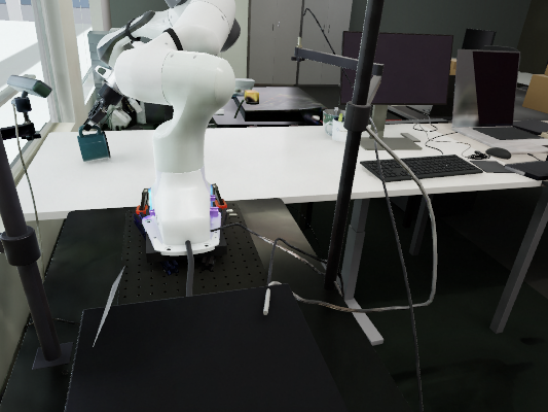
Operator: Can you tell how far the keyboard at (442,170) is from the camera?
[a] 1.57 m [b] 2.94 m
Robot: [a] 1.57 m
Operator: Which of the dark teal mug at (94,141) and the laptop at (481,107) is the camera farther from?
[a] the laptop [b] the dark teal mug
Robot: [a] the laptop
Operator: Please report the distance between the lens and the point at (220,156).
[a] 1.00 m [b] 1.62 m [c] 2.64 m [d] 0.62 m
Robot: [b] 1.62 m
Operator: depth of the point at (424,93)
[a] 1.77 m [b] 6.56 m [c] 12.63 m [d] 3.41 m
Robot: [a] 1.77 m
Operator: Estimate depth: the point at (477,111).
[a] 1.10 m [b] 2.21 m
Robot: [b] 2.21 m
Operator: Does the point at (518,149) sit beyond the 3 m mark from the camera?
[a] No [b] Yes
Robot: [a] No
